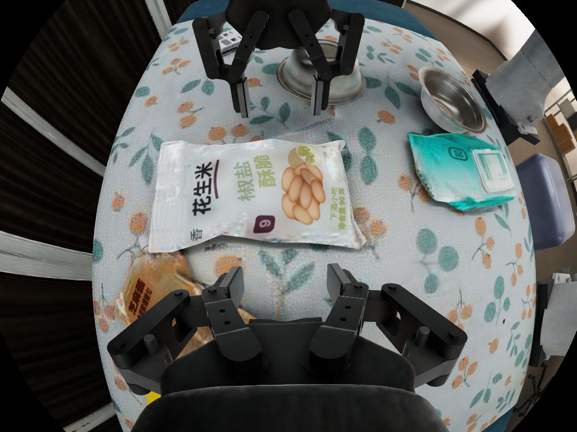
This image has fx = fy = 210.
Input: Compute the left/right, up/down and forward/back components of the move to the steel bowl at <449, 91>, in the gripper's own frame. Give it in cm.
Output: It's 27.5 cm to the right, 23.8 cm up and 12.0 cm forward.
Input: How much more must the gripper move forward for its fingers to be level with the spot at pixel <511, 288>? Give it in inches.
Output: The spot at pixel <511, 288>: 0.7 in.
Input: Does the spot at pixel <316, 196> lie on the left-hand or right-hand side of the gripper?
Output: Pretty sure it's right.
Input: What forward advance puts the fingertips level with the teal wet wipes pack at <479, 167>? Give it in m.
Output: 0.046 m along the approach axis.
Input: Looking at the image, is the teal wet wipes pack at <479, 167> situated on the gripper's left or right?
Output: Right, as far as I can tell.
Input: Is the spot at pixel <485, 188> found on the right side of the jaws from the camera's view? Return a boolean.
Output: true
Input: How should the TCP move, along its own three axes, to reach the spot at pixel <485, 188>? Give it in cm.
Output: In the tool frame, the offset from the fingertips to the spot at pixel <485, 188> is 24.4 cm to the right, 7.5 cm up and 3.6 cm forward.
